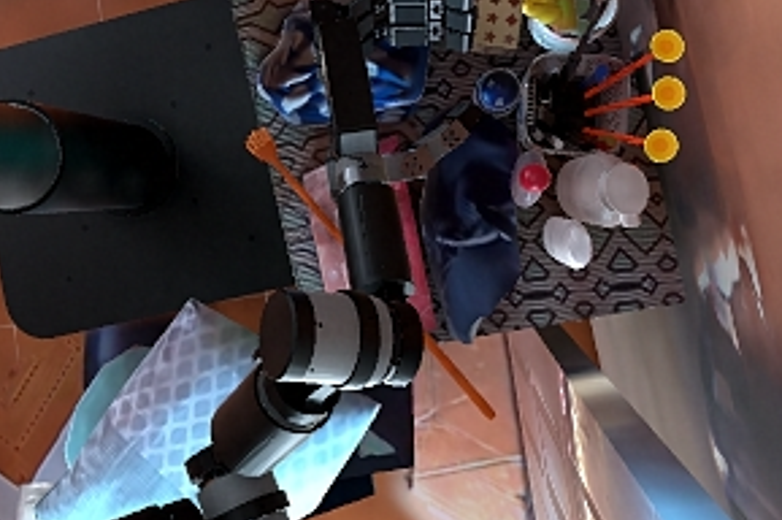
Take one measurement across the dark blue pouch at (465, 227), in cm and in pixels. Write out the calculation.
Actual size ≈ 9.4 cm
Endpoints: (422, 227), (516, 227)
Size in pixels = 516 − 422 = 94 px
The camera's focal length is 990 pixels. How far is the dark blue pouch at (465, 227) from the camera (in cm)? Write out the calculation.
Depth = focal length × actual size / size in pixels = 990 × 9.4 / 94 = 99.0 cm
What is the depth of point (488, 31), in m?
0.984
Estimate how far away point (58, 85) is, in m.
1.896
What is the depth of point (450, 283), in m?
0.986
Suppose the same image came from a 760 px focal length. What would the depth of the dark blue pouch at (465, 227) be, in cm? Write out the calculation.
Depth = focal length × actual size / size in pixels = 760 × 9.4 / 94 = 76.0 cm
